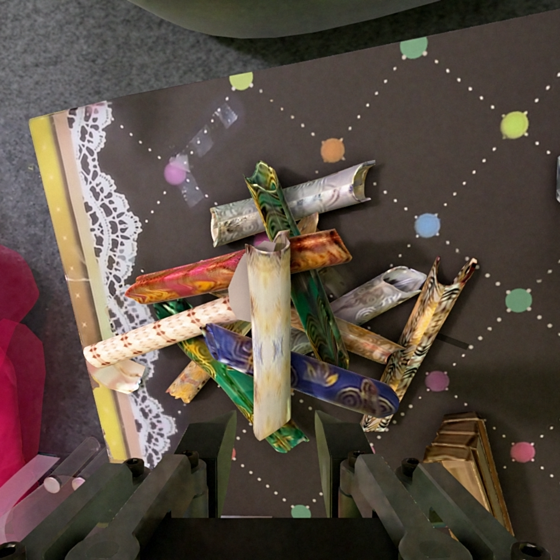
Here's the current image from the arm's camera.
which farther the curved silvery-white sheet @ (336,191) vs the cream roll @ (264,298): curved silvery-white sheet
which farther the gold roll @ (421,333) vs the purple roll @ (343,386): gold roll
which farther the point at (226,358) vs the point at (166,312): point at (166,312)
